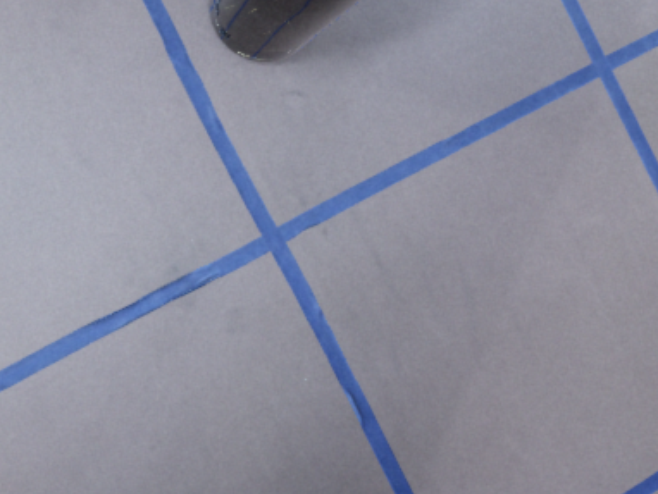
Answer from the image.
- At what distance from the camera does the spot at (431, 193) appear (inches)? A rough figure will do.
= 23
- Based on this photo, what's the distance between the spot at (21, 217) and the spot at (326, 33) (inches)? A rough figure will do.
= 8
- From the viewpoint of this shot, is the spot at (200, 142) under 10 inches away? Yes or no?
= no
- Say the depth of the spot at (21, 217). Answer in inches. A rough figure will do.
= 20
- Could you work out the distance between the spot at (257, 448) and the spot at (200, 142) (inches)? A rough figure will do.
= 7
